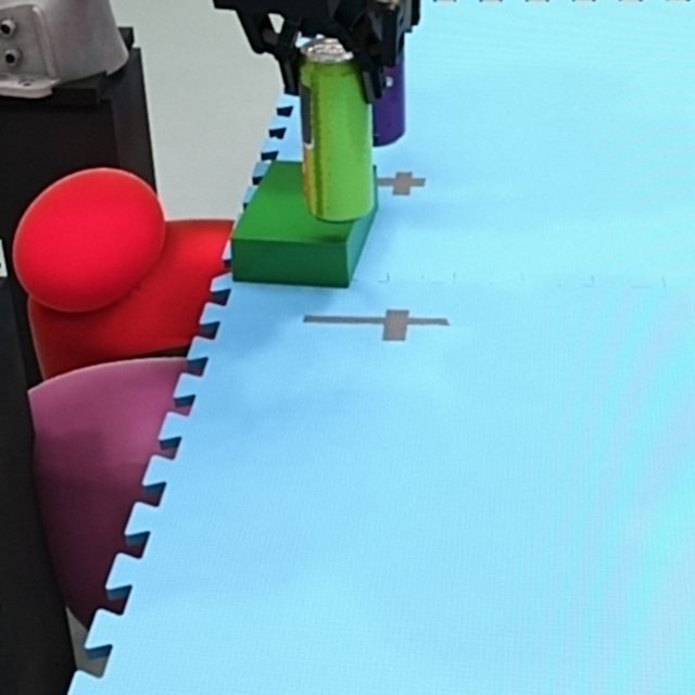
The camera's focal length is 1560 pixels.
Prompt: Please give distance of the green can @ (328,190) from the spot at (463,361). Give it in m.
Response: 0.18

Prompt: What's the camera's distance to the green can @ (328,190)? Give it in m.
Response: 1.28

Prompt: Measure the spot at (693,329) to the spot at (240,629), straight line. Give it in m.
Response: 0.49

